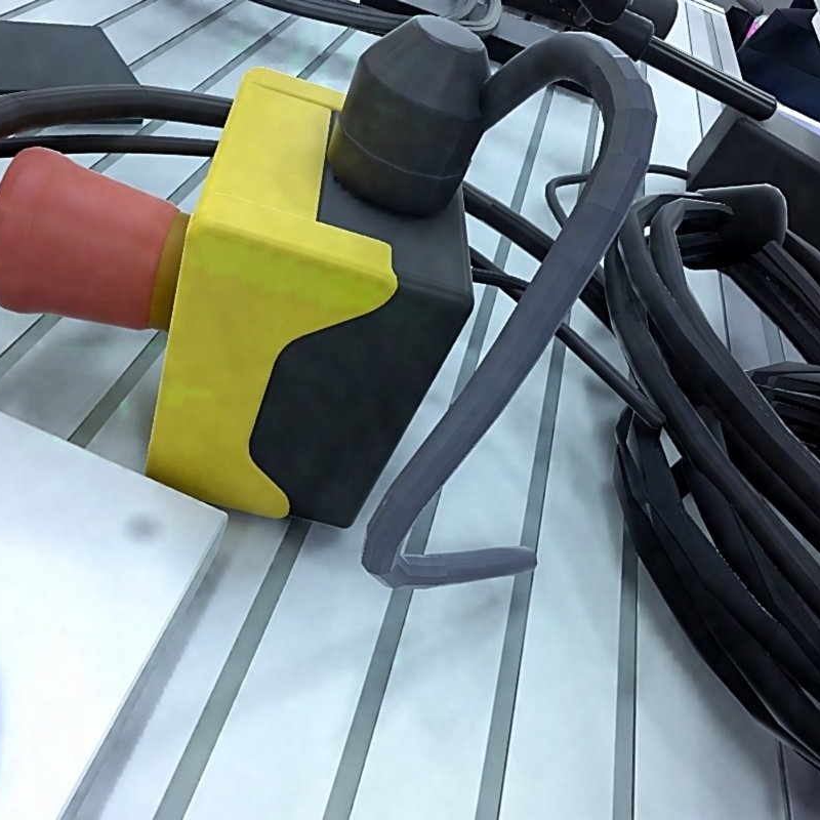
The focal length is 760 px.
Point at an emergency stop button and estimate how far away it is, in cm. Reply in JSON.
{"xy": [287, 345], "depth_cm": 15.0}
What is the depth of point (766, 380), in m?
0.234
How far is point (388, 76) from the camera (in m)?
0.136
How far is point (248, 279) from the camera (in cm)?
13.9
